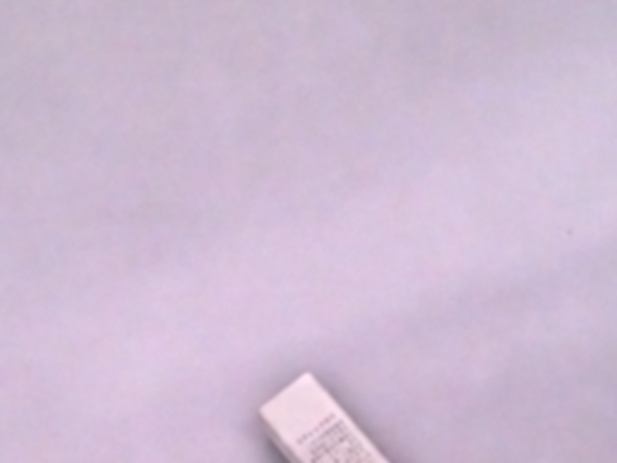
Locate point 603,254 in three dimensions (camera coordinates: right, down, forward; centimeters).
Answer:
(8.7, 0.7, 60.2)

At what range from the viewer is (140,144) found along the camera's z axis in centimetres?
63.7

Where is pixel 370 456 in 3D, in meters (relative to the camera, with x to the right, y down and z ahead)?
(0.017, 0.063, 0.562)

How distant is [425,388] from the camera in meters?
0.591

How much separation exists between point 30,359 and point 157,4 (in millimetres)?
127

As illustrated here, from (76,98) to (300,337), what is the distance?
0.112 m

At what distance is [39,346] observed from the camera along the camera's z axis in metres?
0.612

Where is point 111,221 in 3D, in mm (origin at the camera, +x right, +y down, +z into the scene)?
(-61, -3, 627)

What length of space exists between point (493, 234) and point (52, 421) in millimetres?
143

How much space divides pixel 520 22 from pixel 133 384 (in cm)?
16.6

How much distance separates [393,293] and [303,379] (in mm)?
46

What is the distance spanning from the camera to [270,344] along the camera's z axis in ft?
1.978

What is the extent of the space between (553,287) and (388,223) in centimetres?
5.4

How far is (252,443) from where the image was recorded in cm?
59.0

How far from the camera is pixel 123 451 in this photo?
1.949ft

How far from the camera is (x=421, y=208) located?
61.6 cm

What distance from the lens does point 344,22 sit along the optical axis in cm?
64.6

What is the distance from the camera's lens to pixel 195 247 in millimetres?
620
